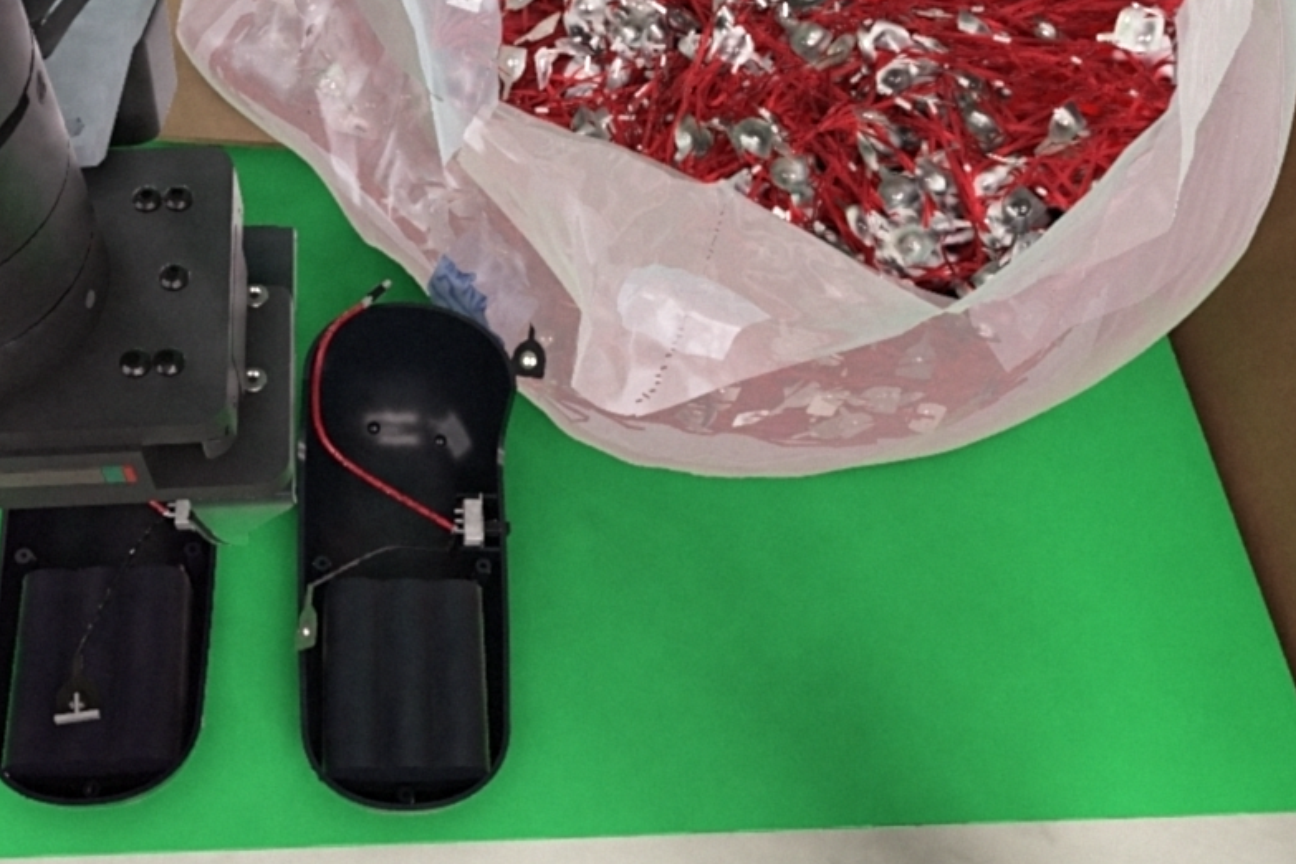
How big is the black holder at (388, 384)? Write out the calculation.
Real size ≈ 14.2 cm
Edge pixels: (400, 814), (410, 301)
Size in the image = √((410 - 400)² + (814 - 301)²) = 513 px
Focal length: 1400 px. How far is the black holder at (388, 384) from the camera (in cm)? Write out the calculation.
Distance = focal length × real size / size in the image = 1400 × 14.2 / 513 = 38.8 cm
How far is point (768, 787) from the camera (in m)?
0.396
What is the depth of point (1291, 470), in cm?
45.3
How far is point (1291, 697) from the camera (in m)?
0.435
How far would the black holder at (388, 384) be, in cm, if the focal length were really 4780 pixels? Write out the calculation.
Distance = focal length × real size / size in the image = 4780 × 14.2 / 513 = 132.3 cm
